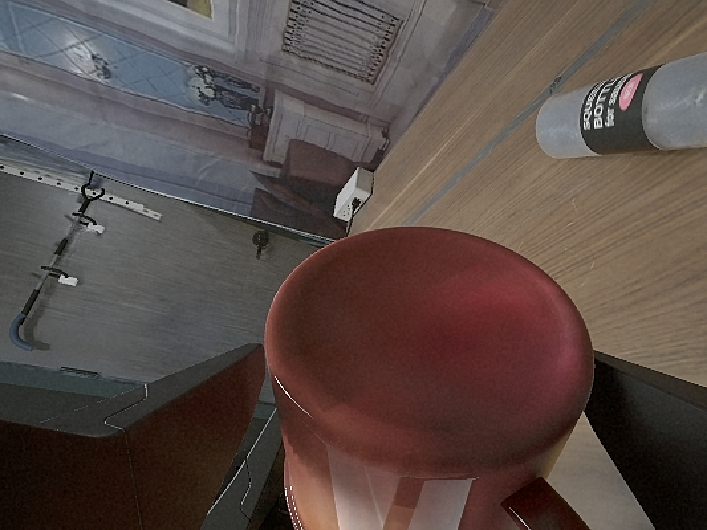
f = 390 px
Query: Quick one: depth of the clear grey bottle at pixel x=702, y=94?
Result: The clear grey bottle at pixel x=702, y=94 is at a depth of 229 mm.
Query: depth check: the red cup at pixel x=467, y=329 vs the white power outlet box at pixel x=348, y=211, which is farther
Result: In terms of distance to the camera, between the red cup at pixel x=467, y=329 and the white power outlet box at pixel x=348, y=211 the larger belongs to the white power outlet box.
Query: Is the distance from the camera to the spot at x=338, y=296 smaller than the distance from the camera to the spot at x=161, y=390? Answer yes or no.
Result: No
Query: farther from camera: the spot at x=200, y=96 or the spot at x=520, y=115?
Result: In terms of distance to the camera, between the spot at x=200, y=96 and the spot at x=520, y=115 the larger belongs to the spot at x=200, y=96.
